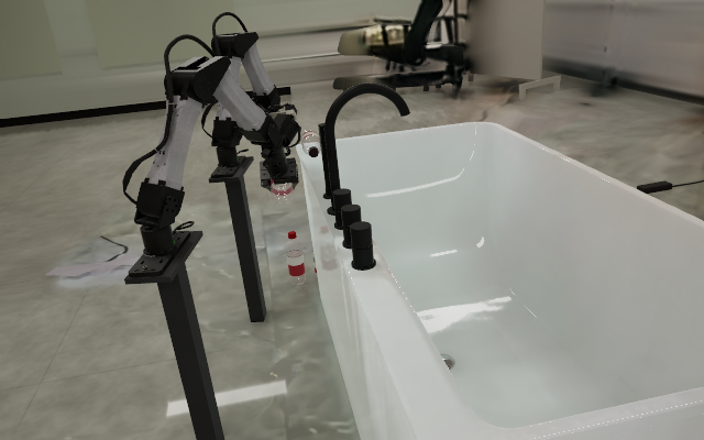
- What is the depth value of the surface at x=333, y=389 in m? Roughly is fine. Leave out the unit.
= 1.6
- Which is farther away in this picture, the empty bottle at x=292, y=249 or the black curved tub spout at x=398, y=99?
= empty bottle
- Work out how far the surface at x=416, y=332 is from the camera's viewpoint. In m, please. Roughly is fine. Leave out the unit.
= 0.8
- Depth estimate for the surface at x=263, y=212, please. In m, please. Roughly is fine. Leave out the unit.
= 3.0
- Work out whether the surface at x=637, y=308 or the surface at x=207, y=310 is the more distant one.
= surface at x=207, y=310
